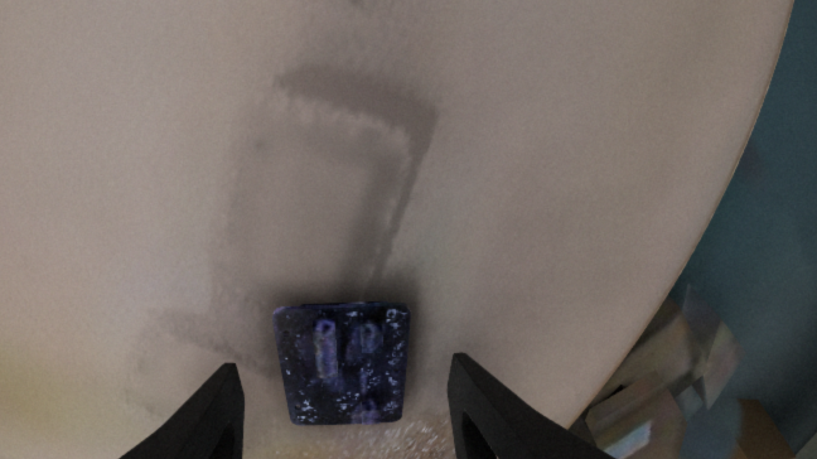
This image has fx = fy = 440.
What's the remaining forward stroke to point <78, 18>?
0.4 inches
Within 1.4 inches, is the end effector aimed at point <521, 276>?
no
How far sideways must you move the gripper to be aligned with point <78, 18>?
2.1 inches left
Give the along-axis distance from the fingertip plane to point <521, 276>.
0.3 inches
